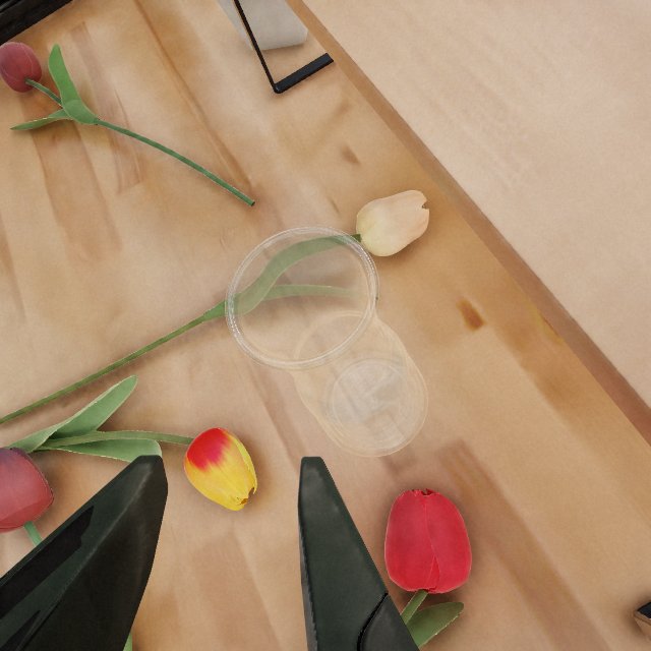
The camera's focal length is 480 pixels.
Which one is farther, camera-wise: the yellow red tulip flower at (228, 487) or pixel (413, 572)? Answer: the yellow red tulip flower at (228, 487)
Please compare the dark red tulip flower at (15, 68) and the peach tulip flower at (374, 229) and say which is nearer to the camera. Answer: the peach tulip flower
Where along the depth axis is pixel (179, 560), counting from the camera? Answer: 25.7 cm
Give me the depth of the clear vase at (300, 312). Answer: 18.1 cm
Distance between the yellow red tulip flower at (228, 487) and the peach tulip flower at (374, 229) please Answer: 15.7 cm
